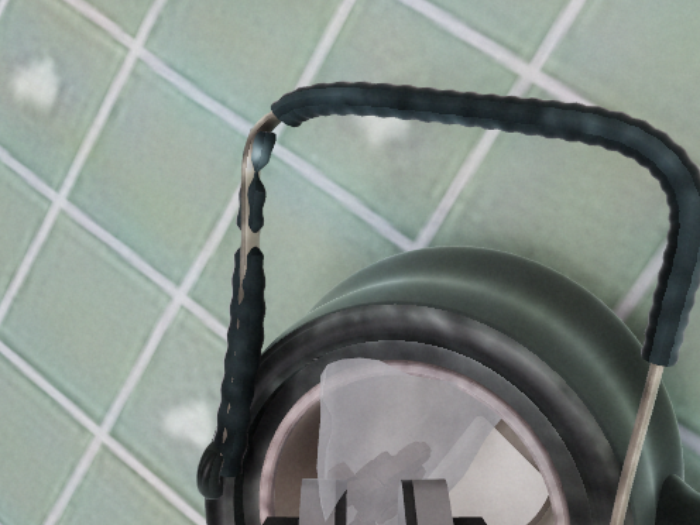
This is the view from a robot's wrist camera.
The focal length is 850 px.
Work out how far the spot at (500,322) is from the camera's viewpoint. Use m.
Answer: Somewhere near 0.143 meters.
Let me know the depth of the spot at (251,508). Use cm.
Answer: I'd say 16.3 centimeters.
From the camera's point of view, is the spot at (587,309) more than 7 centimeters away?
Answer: Yes.
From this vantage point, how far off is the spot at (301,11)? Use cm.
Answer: About 21.8 centimeters.
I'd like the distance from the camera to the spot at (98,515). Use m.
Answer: About 0.249 meters from the camera.
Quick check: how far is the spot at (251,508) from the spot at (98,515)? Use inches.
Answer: It's about 4.2 inches.
